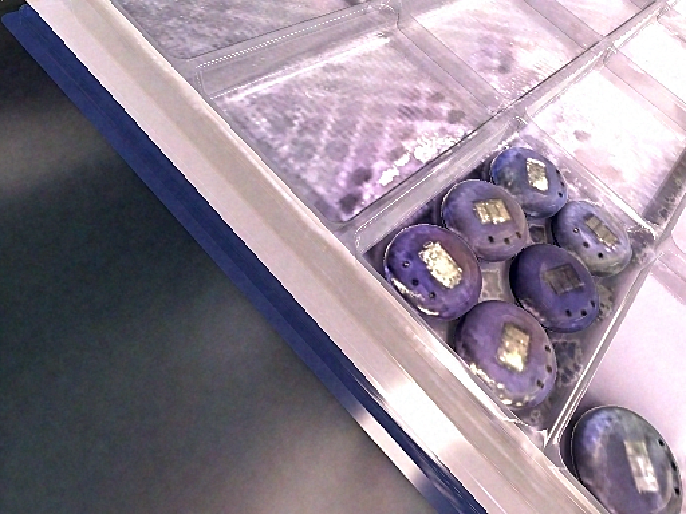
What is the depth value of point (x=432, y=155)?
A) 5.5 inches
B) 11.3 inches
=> A
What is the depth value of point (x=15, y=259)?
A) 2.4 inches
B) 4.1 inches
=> B
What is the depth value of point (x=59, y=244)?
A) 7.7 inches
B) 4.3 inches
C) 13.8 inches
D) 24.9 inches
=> B
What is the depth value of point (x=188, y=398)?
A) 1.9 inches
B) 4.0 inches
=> B
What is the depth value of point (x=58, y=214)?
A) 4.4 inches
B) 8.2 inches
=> A
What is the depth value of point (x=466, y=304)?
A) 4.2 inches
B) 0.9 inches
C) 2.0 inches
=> A
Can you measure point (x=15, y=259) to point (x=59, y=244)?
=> 0.4 inches
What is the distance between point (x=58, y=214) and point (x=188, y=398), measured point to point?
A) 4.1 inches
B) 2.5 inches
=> B
